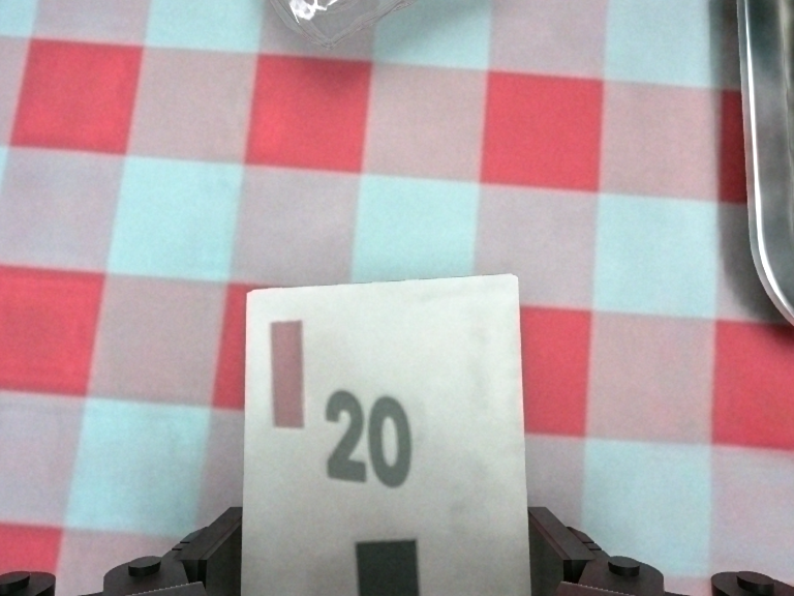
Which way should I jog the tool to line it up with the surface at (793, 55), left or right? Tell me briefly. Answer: Right.
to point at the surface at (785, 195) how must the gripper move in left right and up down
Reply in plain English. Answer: Needs 118 mm to the right and 95 mm up to point at the surface at (785, 195).
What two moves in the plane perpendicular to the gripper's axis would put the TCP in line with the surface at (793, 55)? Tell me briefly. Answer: It's 137 mm to the right and 149 mm up.
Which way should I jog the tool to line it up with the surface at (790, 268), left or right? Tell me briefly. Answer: Hmm, right.
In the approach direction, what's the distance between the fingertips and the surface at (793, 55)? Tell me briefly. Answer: Roughly 30 mm ahead of the tips.
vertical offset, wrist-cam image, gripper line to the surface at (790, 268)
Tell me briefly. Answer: Nudge it 73 mm up.
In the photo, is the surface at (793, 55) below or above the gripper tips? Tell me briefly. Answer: The surface at (793, 55) appears above the gripper tips in the photo.
